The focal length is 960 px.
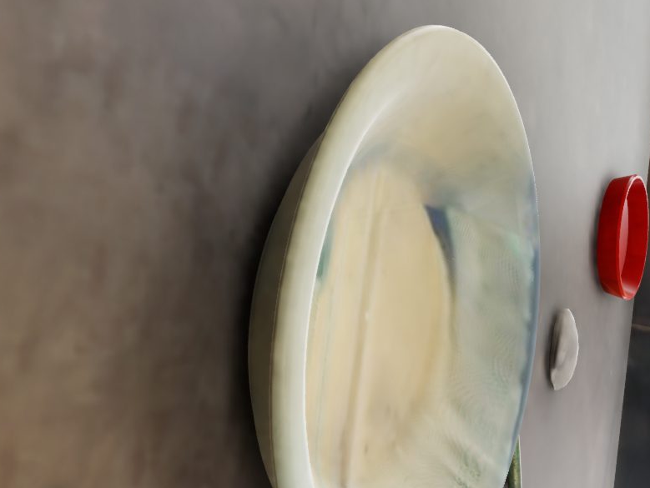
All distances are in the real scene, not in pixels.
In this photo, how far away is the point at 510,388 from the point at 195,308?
0.107m

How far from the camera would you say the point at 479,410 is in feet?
0.783

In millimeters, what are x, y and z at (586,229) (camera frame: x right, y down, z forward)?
(101, -5, 371)

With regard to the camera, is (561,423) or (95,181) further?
(561,423)

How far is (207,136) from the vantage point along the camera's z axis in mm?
164

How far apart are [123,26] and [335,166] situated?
0.039 meters

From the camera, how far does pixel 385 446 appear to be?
0.219m

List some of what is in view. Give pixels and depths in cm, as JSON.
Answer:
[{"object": "oval dish", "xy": [380, 408], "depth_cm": 21.6}, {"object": "red saucer", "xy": [630, 212], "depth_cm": 41.7}]

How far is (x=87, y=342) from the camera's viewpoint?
0.470 feet

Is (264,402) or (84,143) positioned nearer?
(84,143)

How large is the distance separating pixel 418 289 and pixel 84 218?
4.14 inches

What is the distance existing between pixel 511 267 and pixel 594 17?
0.158 m

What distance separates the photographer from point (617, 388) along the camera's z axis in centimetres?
43.4

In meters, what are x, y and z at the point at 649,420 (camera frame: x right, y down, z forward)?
(0.148, 0.081, 0.440)

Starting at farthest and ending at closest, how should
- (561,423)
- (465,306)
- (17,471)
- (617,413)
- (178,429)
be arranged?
1. (617,413)
2. (561,423)
3. (465,306)
4. (178,429)
5. (17,471)

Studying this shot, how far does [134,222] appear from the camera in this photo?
15.0 centimetres

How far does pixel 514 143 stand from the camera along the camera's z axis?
0.751ft

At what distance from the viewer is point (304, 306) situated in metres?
0.150
